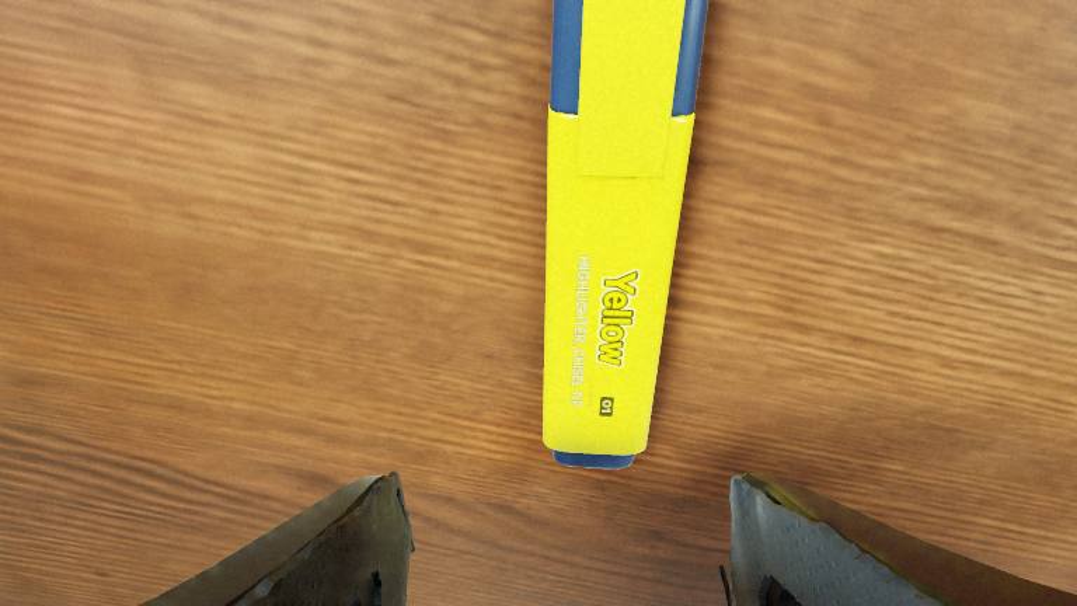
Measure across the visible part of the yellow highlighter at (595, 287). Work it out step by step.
Physical size ≈ 2.3 cm
Endpoints: (545, 284), (668, 293)
Size in the image = √((668 − 545)² + (293 − 284)²) = 123 px
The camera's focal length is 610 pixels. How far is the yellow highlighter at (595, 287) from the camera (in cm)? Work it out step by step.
Depth = focal length × physical size ÷ size in the image = 610 × 2.3 ÷ 123 = 11.4 cm
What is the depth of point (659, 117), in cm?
9.4
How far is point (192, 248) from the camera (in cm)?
12.8
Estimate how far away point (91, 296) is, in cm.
13.6
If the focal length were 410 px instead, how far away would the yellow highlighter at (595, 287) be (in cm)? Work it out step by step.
Depth = focal length × physical size ÷ size in the image = 410 × 2.3 ÷ 123 = 7.7 cm
